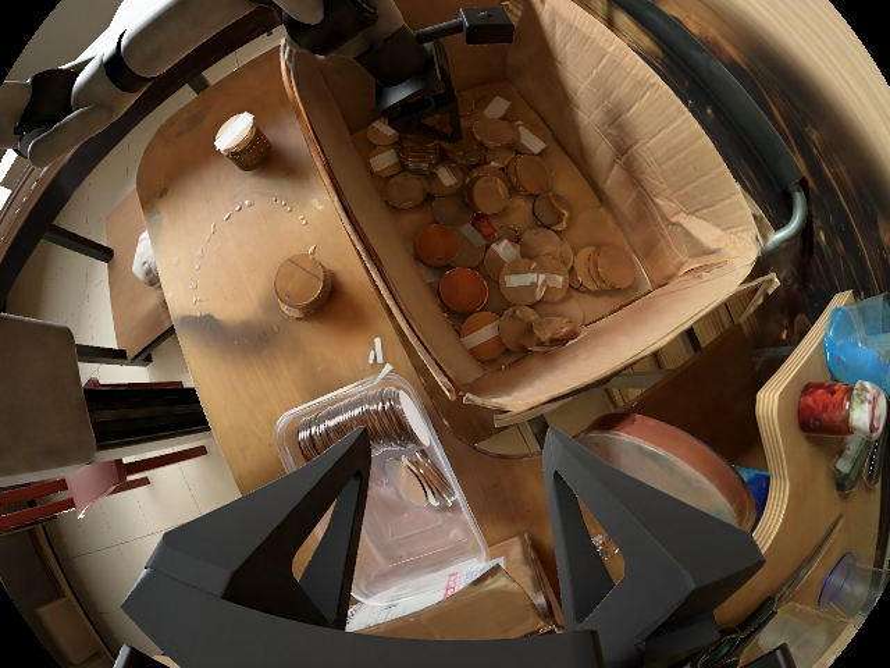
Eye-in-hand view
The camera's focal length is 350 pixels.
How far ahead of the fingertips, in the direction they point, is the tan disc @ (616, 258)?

28 centimetres.

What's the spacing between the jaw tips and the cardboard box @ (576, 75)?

37 centimetres.

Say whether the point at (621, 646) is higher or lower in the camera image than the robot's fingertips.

Lower.

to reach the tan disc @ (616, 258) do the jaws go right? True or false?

True.

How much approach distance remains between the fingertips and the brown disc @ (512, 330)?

23 centimetres.

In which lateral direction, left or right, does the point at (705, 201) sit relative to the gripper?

Right.

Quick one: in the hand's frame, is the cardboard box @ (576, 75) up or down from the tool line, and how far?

21 centimetres up.

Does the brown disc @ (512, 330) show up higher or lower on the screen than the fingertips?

Higher.

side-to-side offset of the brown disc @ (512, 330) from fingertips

6 centimetres to the right.

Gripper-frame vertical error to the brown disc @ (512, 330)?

6 centimetres down.

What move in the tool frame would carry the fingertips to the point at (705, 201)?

21 centimetres to the right; 9 centimetres up; 17 centimetres forward.

